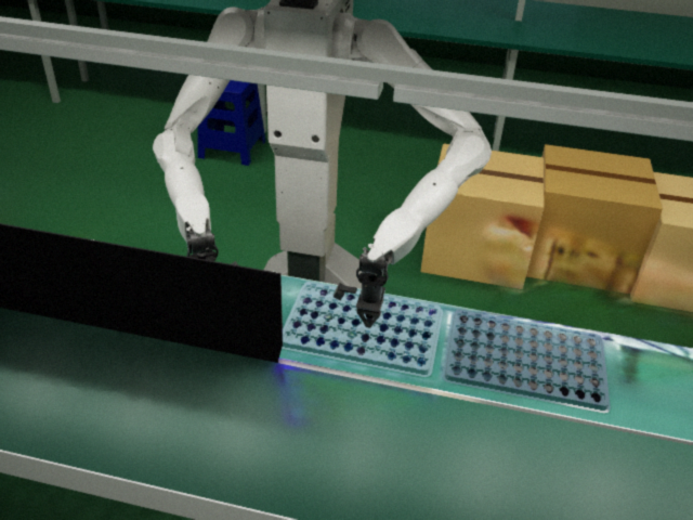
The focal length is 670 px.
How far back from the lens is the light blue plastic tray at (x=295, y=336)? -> 6.3 ft from the camera.
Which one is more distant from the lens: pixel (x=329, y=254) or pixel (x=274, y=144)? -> Pixel (x=329, y=254), it's more distant.
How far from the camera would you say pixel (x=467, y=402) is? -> Around 5.6 ft.
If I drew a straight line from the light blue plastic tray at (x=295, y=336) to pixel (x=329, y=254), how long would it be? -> Close to 2.9 ft.
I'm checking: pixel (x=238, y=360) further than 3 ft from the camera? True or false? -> true
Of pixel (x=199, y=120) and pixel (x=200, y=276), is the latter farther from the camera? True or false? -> false
